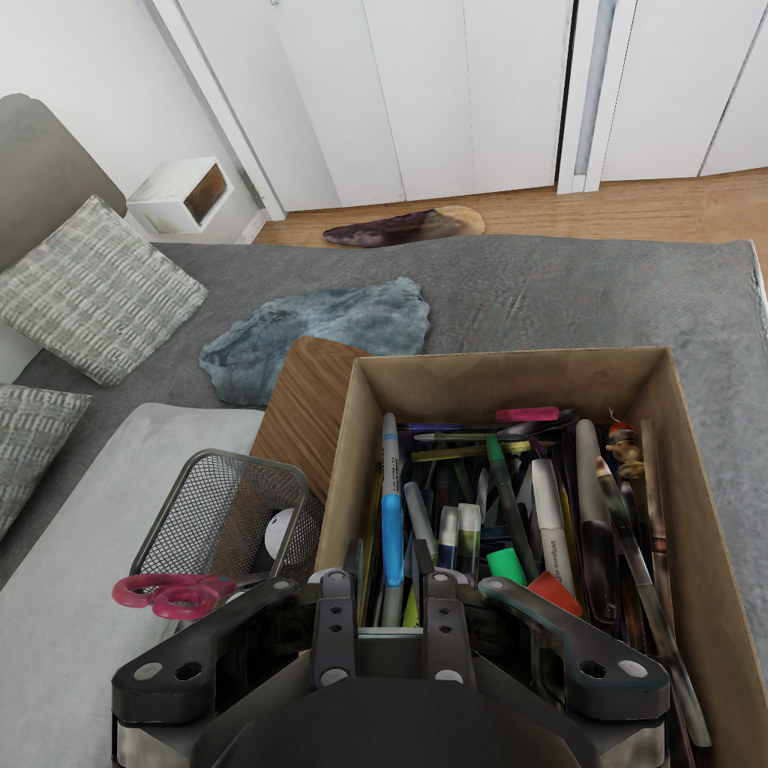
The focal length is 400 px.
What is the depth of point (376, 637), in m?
0.113
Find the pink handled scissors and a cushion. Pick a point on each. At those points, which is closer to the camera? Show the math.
Pink handled scissors: pixel (205, 586), depth ≈ 25.1 cm
Cushion: pixel (136, 292), depth ≈ 121.7 cm
Compare the depths: 25.1 < 121.7
Closer to the camera: pink handled scissors
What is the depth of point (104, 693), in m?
0.542
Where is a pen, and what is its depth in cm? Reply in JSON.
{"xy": [493, 449], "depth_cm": 29.0}
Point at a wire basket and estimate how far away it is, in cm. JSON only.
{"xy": [262, 559], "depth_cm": 34.3}
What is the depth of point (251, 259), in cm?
144.6
